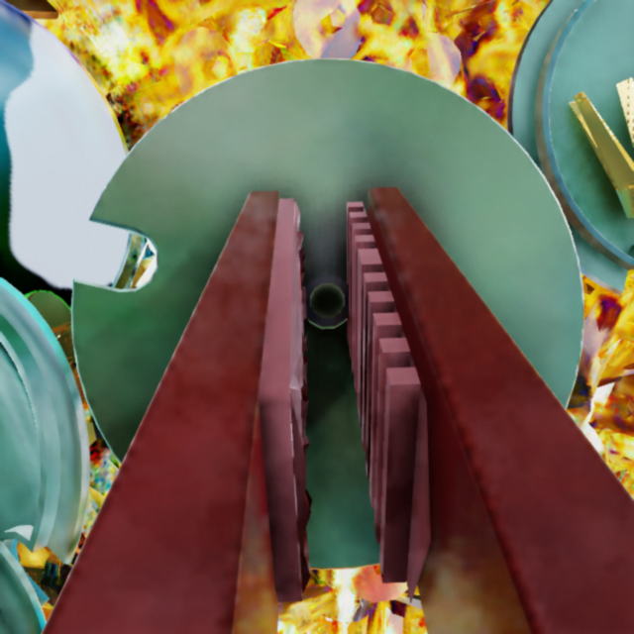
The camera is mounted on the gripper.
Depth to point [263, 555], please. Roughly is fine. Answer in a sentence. Its depth is about 4 cm.
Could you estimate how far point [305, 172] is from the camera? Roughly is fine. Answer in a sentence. Point [305, 172] sits about 9 cm away.
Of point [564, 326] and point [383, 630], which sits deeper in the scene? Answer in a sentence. The more distant is point [383, 630].
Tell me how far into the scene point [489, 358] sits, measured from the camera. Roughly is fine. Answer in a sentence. It's 4 cm away.
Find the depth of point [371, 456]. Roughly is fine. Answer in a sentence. It's about 5 cm away.
